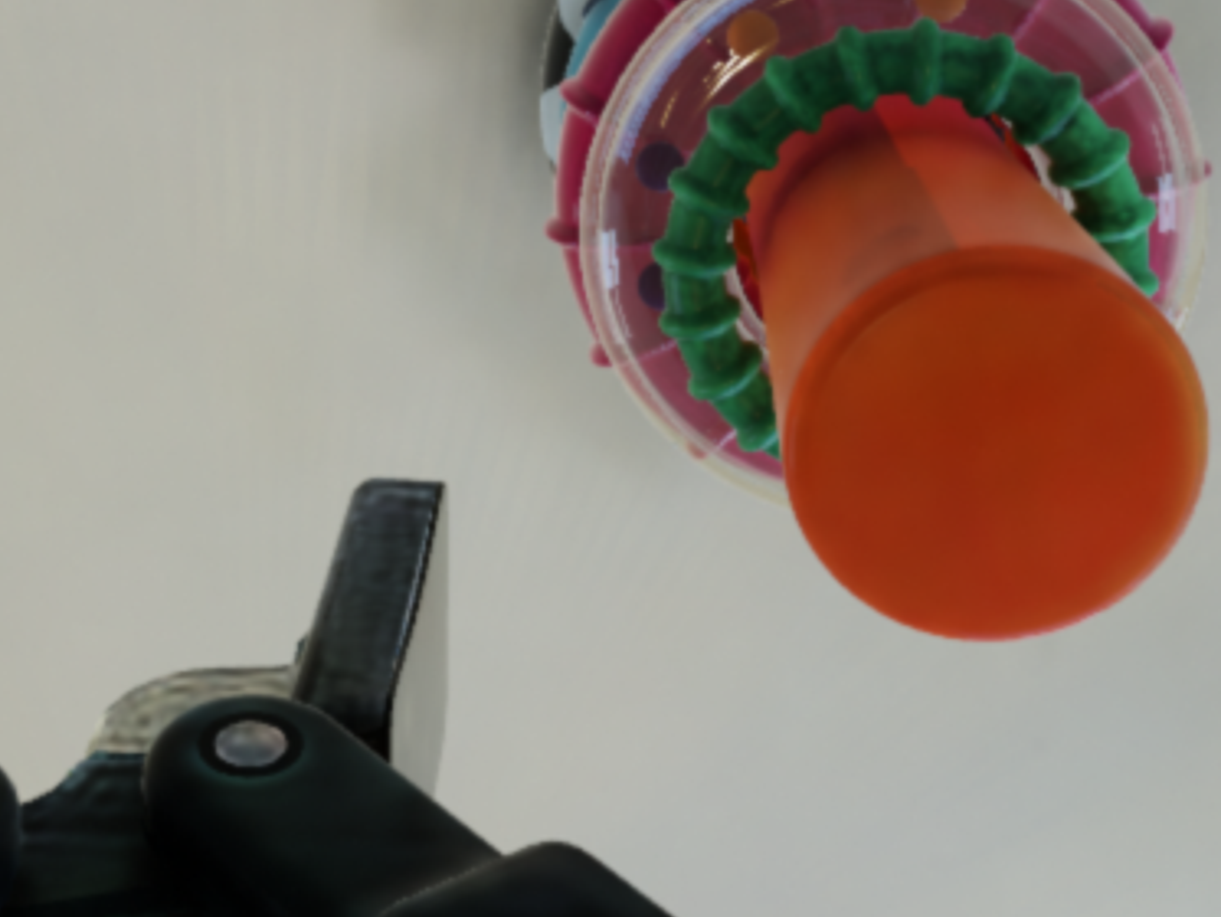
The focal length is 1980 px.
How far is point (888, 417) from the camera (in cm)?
18.8
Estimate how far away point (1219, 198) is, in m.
0.38
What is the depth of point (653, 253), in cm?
25.3
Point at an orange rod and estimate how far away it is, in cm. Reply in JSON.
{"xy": [931, 335], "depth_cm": 18.6}
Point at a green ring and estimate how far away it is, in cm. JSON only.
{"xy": [973, 80], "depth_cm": 24.1}
